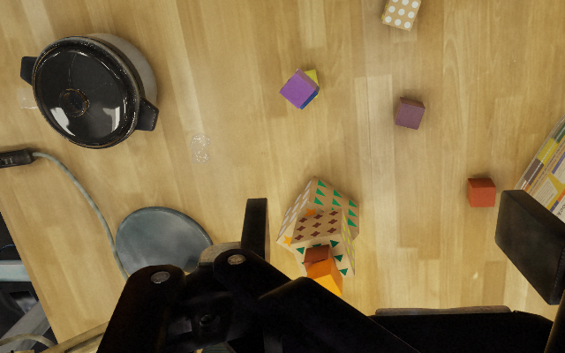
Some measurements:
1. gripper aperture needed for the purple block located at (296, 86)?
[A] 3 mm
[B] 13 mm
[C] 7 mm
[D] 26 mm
D
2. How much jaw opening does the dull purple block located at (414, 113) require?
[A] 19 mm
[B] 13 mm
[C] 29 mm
C
